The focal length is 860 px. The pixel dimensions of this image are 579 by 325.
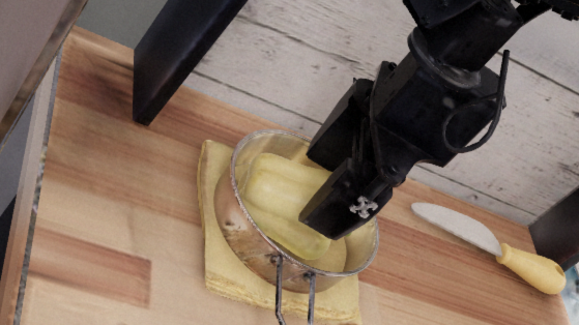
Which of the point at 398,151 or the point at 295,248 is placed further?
the point at 295,248

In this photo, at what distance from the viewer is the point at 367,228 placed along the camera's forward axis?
0.51 metres

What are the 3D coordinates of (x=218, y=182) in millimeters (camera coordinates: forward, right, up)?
(485, -40, -11)

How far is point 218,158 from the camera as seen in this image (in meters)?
0.50

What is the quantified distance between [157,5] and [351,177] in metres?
0.83

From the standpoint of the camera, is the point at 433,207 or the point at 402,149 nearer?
the point at 402,149

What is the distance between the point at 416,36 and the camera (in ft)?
1.33

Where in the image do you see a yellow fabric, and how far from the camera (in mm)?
[230, 281], 450 mm

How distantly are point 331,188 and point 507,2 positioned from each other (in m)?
0.12

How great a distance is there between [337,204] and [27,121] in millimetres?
843

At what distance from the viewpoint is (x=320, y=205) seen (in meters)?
0.43

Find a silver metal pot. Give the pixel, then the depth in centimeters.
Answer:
(291, 281), 46.1 centimeters

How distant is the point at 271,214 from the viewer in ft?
1.53

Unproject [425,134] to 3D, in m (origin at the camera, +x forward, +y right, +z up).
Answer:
(0.422, 0.067, 0.014)

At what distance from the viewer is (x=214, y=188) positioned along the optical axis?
1.596 ft

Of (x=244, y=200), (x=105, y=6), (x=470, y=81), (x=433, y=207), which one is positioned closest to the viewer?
(x=470, y=81)

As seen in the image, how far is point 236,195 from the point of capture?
451 millimetres

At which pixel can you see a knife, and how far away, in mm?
(545, 274), 615 mm

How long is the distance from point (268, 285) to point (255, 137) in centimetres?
8.6

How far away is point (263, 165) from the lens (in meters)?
0.47
